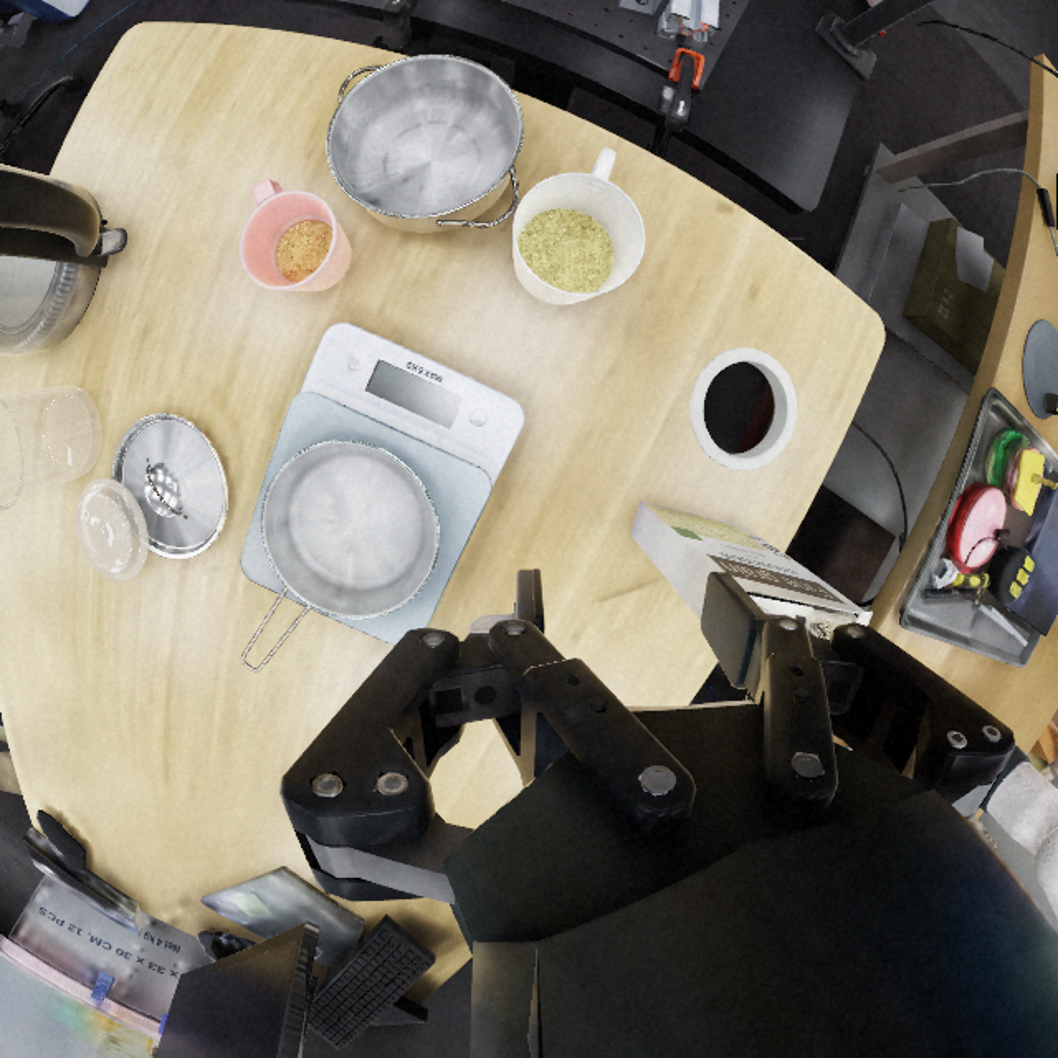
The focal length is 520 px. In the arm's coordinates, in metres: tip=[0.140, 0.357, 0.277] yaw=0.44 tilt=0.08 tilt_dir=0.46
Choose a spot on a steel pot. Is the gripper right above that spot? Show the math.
Steel pot: at (399, 118)
Going straight down, the gripper lands at: (549, 468)
Offset right in the image ≈ -0.112 m
Offset up in the image ≈ 0.262 m
Image right, in the arm's axes = (cos(yaw), sin(yaw)) = (cos(0.44), sin(0.44)) = (0.905, 0.426)
Image up, in the arm's axes = (-sin(yaw), cos(yaw)) = (-0.426, 0.905)
Move = offset right × image right + offset up × image up = -0.112 × (0.905, 0.426) + 0.262 × (-0.426, 0.905) = (-0.213, 0.189) m
Target = tip + move = (0.140, 0.357) + (-0.213, 0.189) = (-0.073, 0.546) m
Length of the move = √((-0.213)² + 0.189²) = 0.285 m
Lined up (within 0.02 m)? 0.285 ≥ 0.02, so no
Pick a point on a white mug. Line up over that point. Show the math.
White mug: at (551, 195)
Going straight down, the gripper lands at: (549, 468)
Offset right in the image ≈ -0.009 m
Offset up in the image ≈ 0.179 m
Image right, in the arm's axes = (cos(yaw), sin(yaw)) = (cos(0.44), sin(0.44)) = (0.905, 0.426)
Image up, in the arm's axes = (-sin(yaw), cos(yaw)) = (-0.426, 0.905)
Move = offset right × image right + offset up × image up = -0.009 × (0.905, 0.426) + 0.179 × (-0.426, 0.905) = (-0.084, 0.158) m
Target = tip + move = (0.140, 0.357) + (-0.084, 0.158) = (0.056, 0.515) m
Length of the move = √((-0.084)² + 0.158²) = 0.179 m
Lined up before the move (within 0.02 m)? 0.179 ≥ 0.02, so no
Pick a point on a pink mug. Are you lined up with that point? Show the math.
Pink mug: at (262, 232)
Going straight down, the gripper lands at: (549, 468)
Offset right in the image ≈ -0.190 m
Offset up in the image ≈ 0.167 m
Image right, in the arm's axes = (cos(yaw), sin(yaw)) = (cos(0.44), sin(0.44)) = (0.905, 0.426)
Image up, in the arm's axes = (-sin(yaw), cos(yaw)) = (-0.426, 0.905)
Move = offset right × image right + offset up × image up = -0.190 × (0.905, 0.426) + 0.167 × (-0.426, 0.905) = (-0.243, 0.070) m
Target = tip + move = (0.140, 0.357) + (-0.243, 0.070) = (-0.103, 0.427) m
Length of the move = √((-0.243)² + 0.070²) = 0.253 m
Lined up (within 0.02 m)? 0.253 ≥ 0.02, so no
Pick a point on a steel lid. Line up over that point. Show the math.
Steel lid: at (167, 455)
Going straight down, the gripper lands at: (549, 468)
Offset right in the image ≈ -0.298 m
Offset up in the image ≈ 0.020 m
Image right, in the arm's axes = (cos(yaw), sin(yaw)) = (cos(0.44), sin(0.44)) = (0.905, 0.426)
Image up, in the arm's axes = (-sin(yaw), cos(yaw)) = (-0.426, 0.905)
Move = offset right × image right + offset up × image up = -0.298 × (0.905, 0.426) + 0.020 × (-0.426, 0.905) = (-0.278, -0.109) m
Target = tip + move = (0.140, 0.357) + (-0.278, -0.109) = (-0.138, 0.248) m
Length of the move = √((-0.278)² + (-0.109)²) = 0.299 m
Lined up before the move (within 0.02 m)? 0.299 ≥ 0.02, so no
